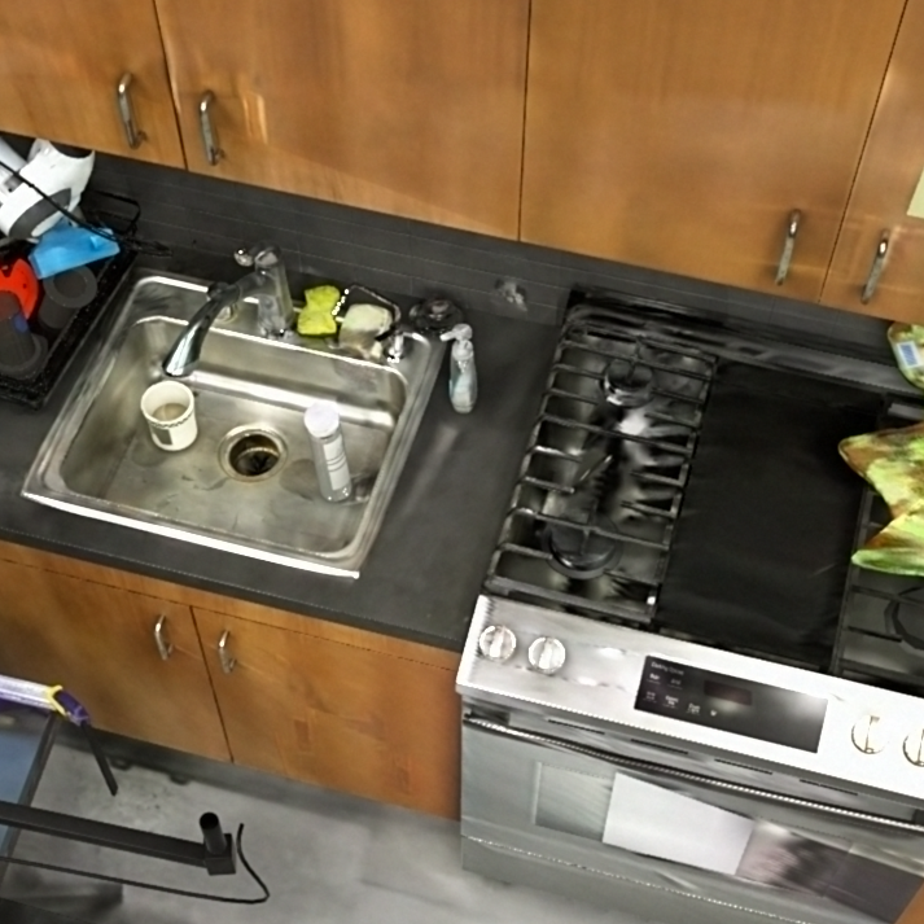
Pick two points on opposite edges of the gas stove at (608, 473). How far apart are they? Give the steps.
Real span ≈ 24.1 cm
Opposite edges: (525, 453), (681, 492)
Apparent span = √((681 - 525)² + (492 - 453)²) = 161 px
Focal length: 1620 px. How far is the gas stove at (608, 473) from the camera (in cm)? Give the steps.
Depth = focal length × real span / apparent span = 1620 × 24.1 / 161 = 242.5 cm
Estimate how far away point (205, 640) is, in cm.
266.1
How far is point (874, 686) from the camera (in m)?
2.26
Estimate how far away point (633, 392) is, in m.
2.50
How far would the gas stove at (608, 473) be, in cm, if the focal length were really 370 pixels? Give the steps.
Depth = focal length × real span / apparent span = 370 × 24.1 / 161 = 55.4 cm
